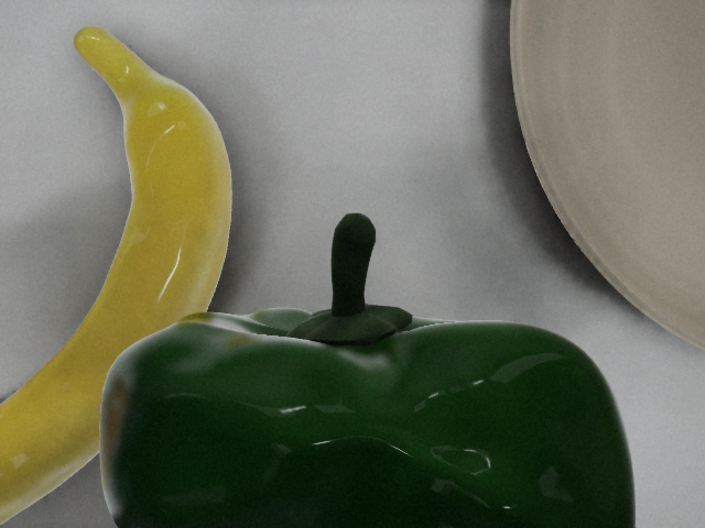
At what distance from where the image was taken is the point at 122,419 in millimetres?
60

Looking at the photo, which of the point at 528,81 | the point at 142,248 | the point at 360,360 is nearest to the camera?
the point at 360,360

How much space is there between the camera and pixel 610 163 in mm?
192

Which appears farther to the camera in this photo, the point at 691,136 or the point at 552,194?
the point at 691,136

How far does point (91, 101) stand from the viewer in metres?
0.195

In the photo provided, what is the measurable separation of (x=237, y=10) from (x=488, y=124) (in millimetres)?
106

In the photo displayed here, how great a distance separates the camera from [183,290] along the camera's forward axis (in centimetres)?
16.5

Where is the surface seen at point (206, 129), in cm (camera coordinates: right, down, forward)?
(-4.9, -4.5, 17.3)

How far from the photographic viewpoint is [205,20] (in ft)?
0.641

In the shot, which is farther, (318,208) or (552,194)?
(318,208)

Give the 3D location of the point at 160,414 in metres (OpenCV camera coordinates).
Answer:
(-0.022, 0.017, 0.057)

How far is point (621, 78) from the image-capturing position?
19.2 cm

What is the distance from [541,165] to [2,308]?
0.204m

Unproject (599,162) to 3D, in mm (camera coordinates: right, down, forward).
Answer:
(93, -38, 192)

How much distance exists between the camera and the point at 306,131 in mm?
196

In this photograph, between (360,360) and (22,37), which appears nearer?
(360,360)

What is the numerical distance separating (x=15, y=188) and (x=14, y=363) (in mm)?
67

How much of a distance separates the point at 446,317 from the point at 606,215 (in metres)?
0.070

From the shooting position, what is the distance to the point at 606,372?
7.85 inches

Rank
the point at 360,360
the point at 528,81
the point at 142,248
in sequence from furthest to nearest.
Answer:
the point at 528,81
the point at 142,248
the point at 360,360

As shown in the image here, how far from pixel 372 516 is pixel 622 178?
0.180 m

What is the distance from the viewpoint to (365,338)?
7.0cm

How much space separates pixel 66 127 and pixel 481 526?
0.204 meters
